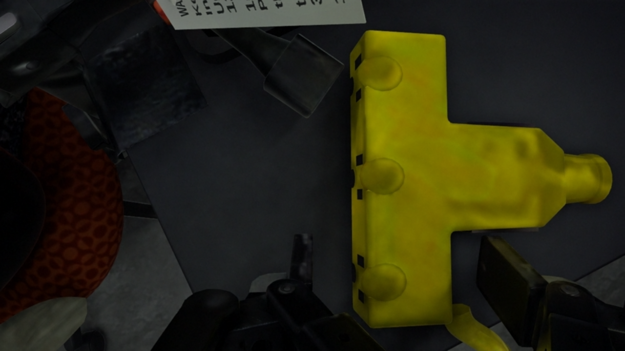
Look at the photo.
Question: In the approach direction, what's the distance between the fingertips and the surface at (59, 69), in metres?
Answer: Roughly 0.033 metres.

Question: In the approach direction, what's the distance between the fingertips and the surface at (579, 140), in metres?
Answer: Roughly 0.037 metres.

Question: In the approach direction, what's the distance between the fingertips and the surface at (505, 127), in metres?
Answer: Roughly 0.007 metres.

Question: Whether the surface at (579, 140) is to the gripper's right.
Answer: Yes.

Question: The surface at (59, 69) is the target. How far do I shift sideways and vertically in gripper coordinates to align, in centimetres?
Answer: 13.8 centimetres to the left / 6.9 centimetres up.

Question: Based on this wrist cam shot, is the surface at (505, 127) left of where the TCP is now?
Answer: No.

